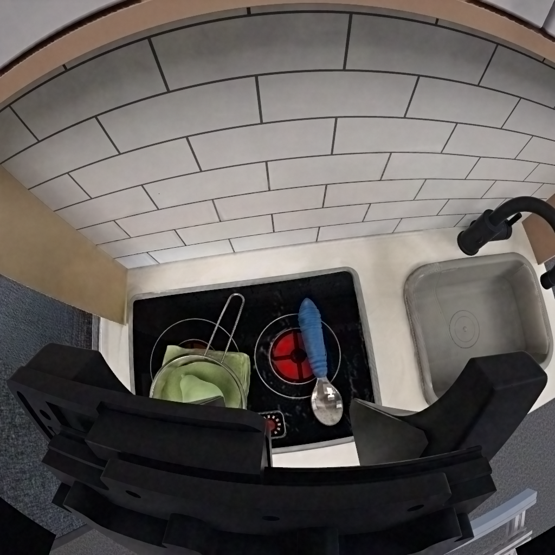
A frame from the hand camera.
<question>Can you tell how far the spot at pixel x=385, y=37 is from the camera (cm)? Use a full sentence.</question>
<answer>The range from the camera to the spot at pixel x=385, y=37 is 10.4 cm.</answer>
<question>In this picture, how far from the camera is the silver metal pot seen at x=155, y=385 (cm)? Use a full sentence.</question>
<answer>The distance between the lens and the silver metal pot seen at x=155, y=385 is 25.0 cm.</answer>
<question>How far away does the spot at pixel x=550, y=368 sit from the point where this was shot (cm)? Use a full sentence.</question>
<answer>The camera's distance to the spot at pixel x=550, y=368 comes out to 25.7 cm.</answer>
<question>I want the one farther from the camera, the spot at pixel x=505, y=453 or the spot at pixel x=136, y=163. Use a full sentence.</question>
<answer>Between the spot at pixel x=505, y=453 and the spot at pixel x=136, y=163, the object deeper in the scene is the spot at pixel x=505, y=453.</answer>
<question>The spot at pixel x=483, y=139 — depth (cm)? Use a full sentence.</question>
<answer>The spot at pixel x=483, y=139 lies at roughly 17.5 cm from the camera.</answer>
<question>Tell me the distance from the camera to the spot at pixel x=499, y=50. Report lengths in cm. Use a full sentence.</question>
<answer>The camera depth at the spot at pixel x=499, y=50 is 9.5 cm.</answer>
